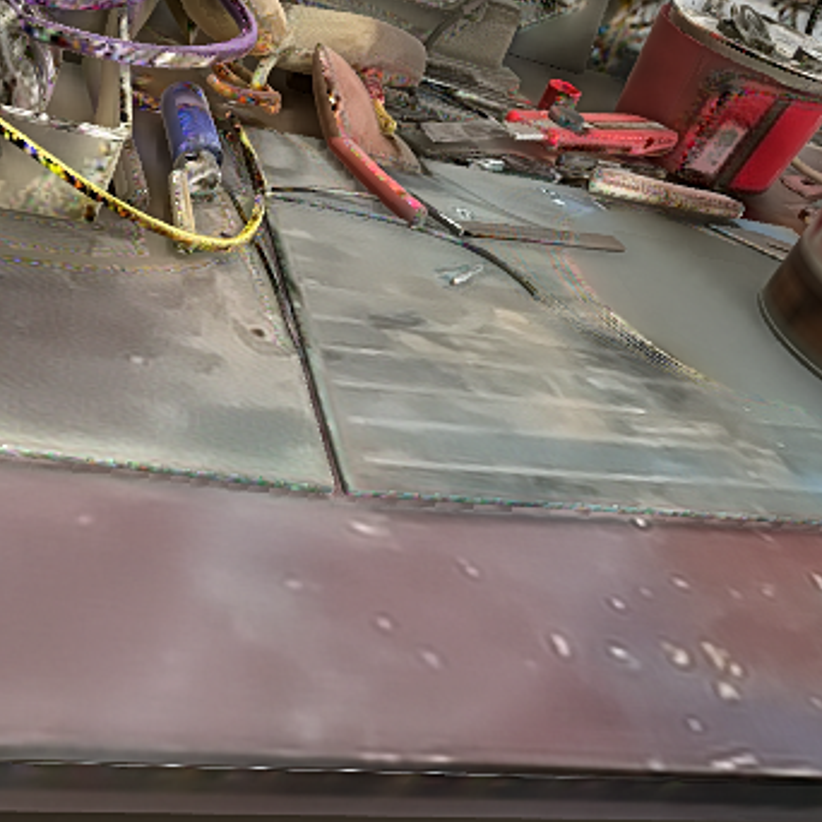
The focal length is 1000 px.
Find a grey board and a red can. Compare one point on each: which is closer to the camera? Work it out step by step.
Grey board: at (186, 366), depth ≈ 35.9 cm
Red can: at (719, 109), depth ≈ 63.9 cm
Depths: 35.9 < 63.9
Closer to the camera: grey board
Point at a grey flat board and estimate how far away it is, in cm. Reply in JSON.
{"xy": [703, 412], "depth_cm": 44.1}
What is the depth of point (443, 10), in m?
0.648
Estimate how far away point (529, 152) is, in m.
0.614
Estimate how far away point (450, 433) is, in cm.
37.5
